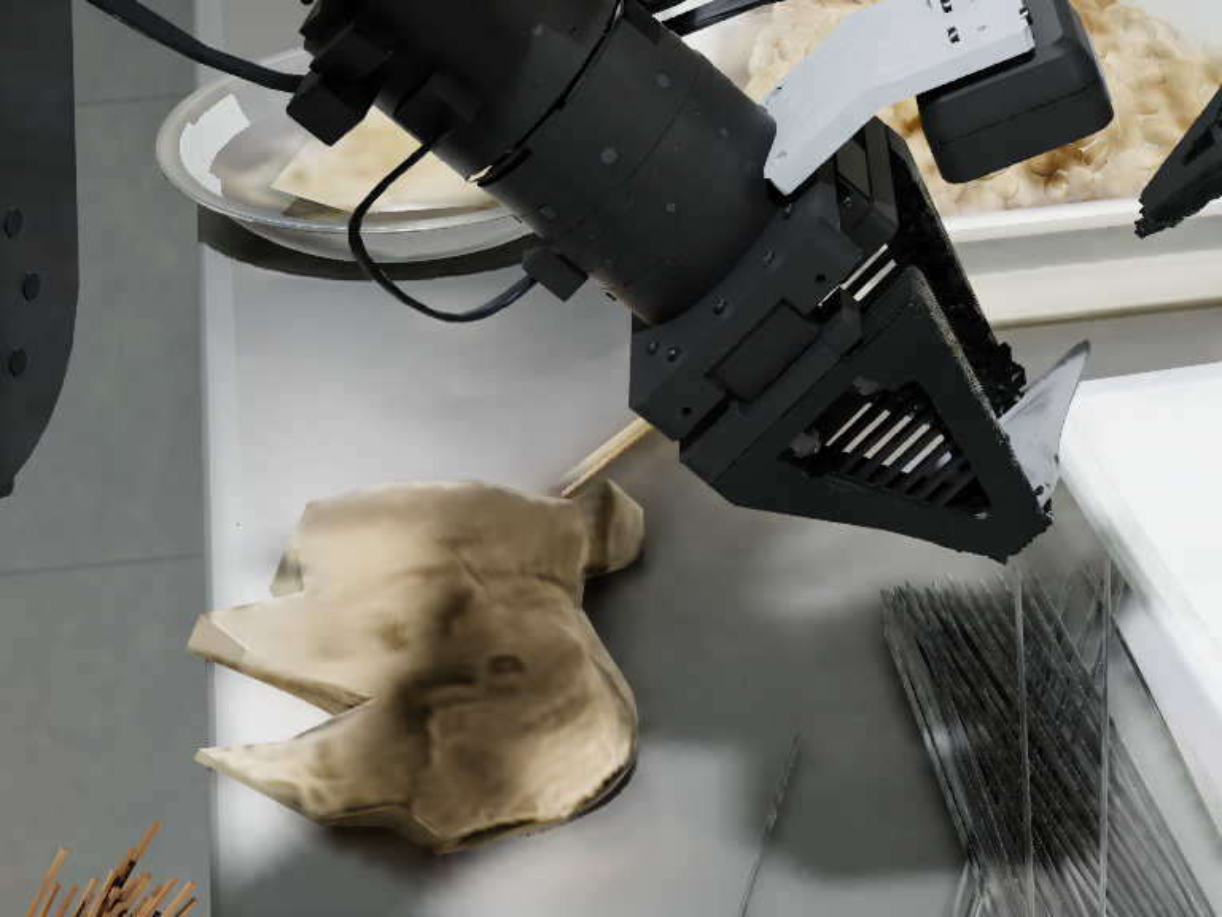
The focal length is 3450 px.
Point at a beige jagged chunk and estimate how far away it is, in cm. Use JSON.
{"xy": [428, 655], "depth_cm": 108.1}
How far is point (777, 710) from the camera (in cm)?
109.6
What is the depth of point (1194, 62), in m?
1.39
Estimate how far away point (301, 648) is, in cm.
111.4
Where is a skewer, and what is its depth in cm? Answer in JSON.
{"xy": [1103, 836], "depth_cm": 101.2}
